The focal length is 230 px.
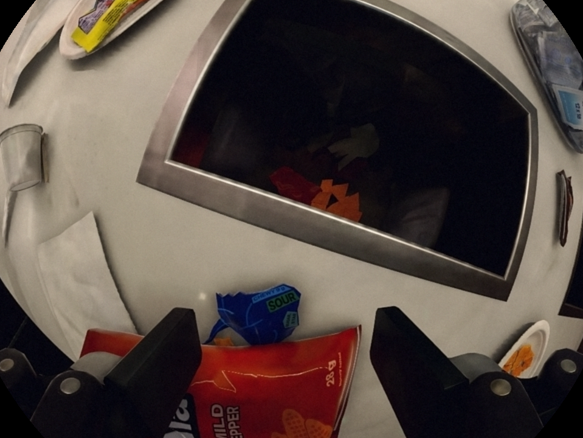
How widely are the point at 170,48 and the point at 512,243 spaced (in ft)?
0.961

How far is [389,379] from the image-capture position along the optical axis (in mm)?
47

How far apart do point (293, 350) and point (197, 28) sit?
0.203 meters

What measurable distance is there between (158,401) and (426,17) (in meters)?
0.251

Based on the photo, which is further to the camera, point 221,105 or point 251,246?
point 221,105

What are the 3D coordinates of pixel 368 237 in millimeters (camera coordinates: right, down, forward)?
(41, 10, 116)

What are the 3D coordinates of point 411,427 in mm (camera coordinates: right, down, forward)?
(27, 47, 31)

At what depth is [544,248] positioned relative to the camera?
0.123 meters

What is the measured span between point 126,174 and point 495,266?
28.3 cm

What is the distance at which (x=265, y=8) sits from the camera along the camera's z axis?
13.2 centimetres

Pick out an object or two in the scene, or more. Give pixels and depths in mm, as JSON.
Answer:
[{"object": "blue crumpled wrapper", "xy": [262, 319], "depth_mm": 106}, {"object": "plate", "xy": [504, 358], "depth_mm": 112}, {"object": "torn yellow wrapper", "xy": [101, 36], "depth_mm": 84}, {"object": "plastic cup", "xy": [35, 161], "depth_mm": 95}, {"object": "flat white napkin", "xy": [78, 307], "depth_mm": 112}]

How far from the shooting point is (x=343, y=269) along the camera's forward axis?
0.389 feet

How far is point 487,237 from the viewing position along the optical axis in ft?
0.511

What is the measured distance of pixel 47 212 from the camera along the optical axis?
11.2 centimetres

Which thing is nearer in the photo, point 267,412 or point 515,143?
point 267,412

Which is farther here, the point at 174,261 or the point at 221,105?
the point at 221,105

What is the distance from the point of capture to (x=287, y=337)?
0.398ft

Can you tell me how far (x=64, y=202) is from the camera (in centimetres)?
11.2
